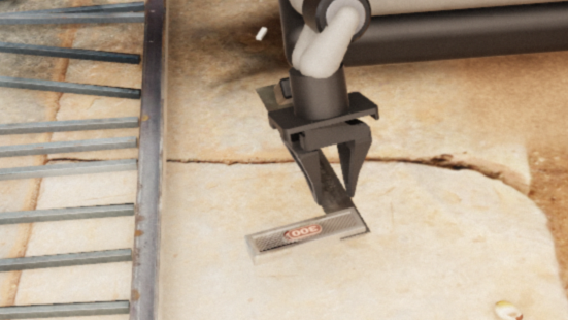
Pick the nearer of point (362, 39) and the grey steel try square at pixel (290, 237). the grey steel try square at pixel (290, 237)
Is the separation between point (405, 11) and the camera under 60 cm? no
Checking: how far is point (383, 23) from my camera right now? 139 cm
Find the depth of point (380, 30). 139 cm
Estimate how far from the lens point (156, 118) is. 141 cm
